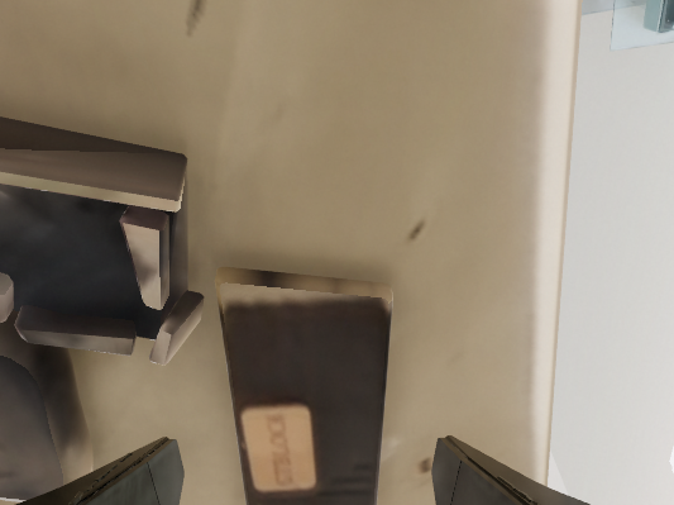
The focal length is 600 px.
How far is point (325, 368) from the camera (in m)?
0.122
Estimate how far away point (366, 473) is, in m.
0.141
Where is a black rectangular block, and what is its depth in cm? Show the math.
Position in the image: (296, 404)
Edge pixels: (228, 386), (386, 386)
Span in pixels = 386 - 228 = 158 px
True span: about 3.3 cm
Depth = focal length * true span / span in pixels = 600 * 3.3 / 158 = 12.5 cm
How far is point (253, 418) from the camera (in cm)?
13.1
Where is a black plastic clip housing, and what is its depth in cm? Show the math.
Position in the image: (57, 217)
Edge pixels: (36, 344), (75, 131)
Span in pixels = sqrt((75 - 36)^2 + (344 - 131)^2) = 217 px
True span: about 3.5 cm
Depth = focal length * true span / span in pixels = 600 * 3.5 / 217 = 9.7 cm
